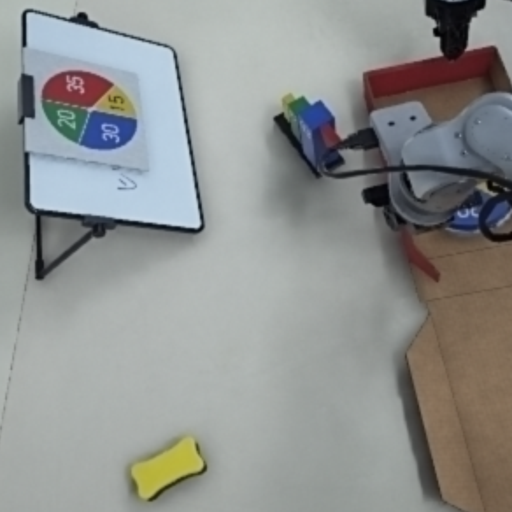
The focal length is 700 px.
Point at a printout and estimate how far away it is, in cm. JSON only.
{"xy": [83, 118], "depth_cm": 80.3}
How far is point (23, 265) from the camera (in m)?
0.845
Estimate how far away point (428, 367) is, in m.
0.695
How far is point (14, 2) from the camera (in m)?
1.069
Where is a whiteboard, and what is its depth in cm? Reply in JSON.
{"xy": [169, 139], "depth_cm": 86.2}
